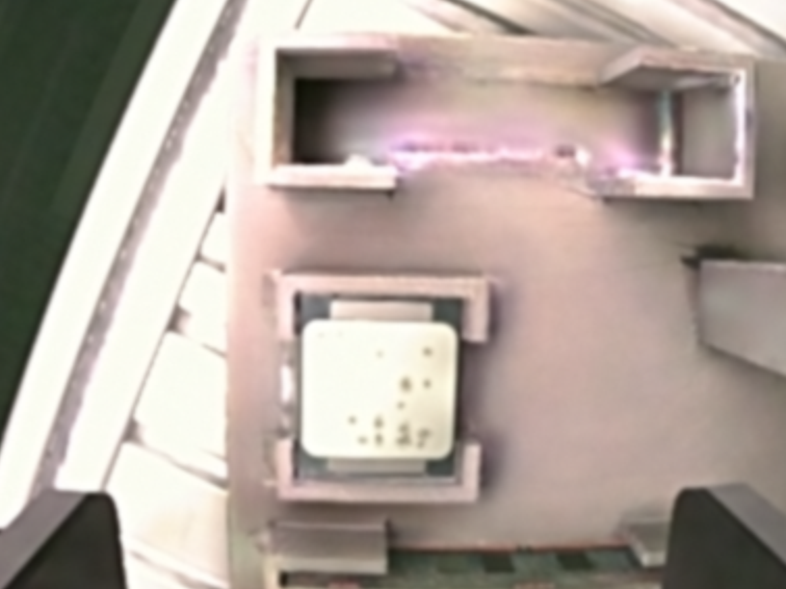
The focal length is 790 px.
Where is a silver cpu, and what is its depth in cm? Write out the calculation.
Location: (348, 356)
Endpoints: (378, 476), (382, 295)
Apparent span = √((382 − 378)² + (476 − 295)²) = 181 px
True span ≈ 5.2 cm
Depth = focal length × true span / apparent span = 790 × 5.2 / 181 = 22.7 cm
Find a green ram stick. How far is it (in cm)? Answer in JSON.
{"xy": [579, 575], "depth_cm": 21.1}
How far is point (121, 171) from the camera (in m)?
0.233
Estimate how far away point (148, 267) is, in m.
0.235
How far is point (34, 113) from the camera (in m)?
1.055
